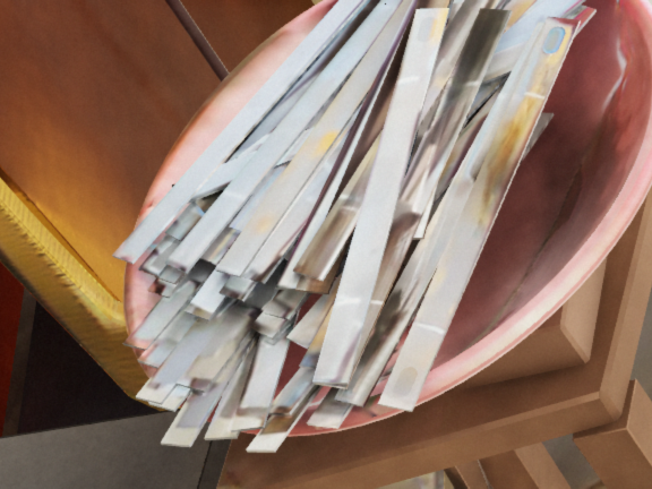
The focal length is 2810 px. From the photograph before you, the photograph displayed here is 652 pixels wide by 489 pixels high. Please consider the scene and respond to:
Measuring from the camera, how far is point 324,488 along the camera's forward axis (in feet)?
5.67

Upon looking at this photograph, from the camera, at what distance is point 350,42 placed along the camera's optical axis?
5.847ft

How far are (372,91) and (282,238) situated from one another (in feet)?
0.37

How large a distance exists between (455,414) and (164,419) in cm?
29.9

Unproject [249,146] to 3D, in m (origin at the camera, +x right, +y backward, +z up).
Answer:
(-0.048, -1.779, 0.062)

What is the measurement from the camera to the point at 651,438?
1.67 metres

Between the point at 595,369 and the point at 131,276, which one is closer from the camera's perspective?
the point at 595,369

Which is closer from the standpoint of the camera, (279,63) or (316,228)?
(316,228)

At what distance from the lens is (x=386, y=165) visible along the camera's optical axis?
5.500 feet

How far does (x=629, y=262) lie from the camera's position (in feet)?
5.59

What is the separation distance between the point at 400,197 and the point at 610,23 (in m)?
0.18

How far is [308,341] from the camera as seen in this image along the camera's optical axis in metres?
1.64

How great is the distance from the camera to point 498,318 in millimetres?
1648

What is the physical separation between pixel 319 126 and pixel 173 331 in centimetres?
15.7

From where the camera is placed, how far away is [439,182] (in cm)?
167.1

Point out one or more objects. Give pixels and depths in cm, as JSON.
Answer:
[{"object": "stained strip", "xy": [532, 101], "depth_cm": 166.3}, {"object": "heaped metal strip", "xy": [242, 182], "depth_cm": 174.7}, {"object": "flat strip", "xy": [469, 82], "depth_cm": 169.4}, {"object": "grey strip", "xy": [362, 273], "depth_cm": 163.4}]

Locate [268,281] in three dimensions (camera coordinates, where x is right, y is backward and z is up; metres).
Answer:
(-0.035, -1.702, -0.022)
